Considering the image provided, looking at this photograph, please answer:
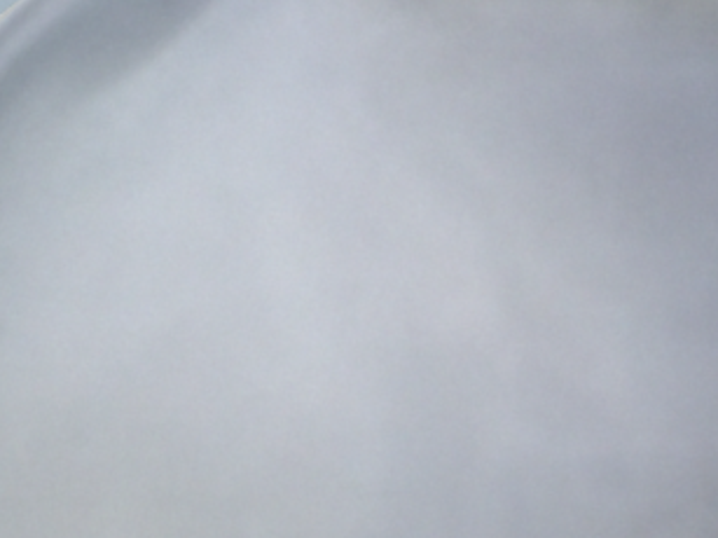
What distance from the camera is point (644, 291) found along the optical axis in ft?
0.267

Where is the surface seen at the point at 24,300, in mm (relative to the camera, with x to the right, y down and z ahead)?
(-18, 2, 92)

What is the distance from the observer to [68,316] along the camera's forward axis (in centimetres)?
8.9

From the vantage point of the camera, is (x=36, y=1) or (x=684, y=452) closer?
(x=684, y=452)

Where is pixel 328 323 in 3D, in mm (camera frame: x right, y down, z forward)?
(-1, 3, 82)

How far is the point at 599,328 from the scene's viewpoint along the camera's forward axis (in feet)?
0.263

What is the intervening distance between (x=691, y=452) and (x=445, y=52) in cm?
2.5

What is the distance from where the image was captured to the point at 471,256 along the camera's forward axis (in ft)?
0.269

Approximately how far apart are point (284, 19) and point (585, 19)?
16 mm

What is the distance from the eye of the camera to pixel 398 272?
8.2 centimetres

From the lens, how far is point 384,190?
0.084 m

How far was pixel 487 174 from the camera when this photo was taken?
3.33 inches

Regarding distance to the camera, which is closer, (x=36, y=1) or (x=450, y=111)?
(x=450, y=111)

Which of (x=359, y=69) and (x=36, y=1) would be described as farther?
(x=36, y=1)

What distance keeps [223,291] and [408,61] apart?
16mm

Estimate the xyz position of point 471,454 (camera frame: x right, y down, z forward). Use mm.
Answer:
(5, 9, 78)

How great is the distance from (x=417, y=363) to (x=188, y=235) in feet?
0.049

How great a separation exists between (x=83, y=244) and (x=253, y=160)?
0.036 feet

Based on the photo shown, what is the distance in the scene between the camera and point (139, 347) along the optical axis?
86 millimetres

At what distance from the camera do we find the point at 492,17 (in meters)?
0.092
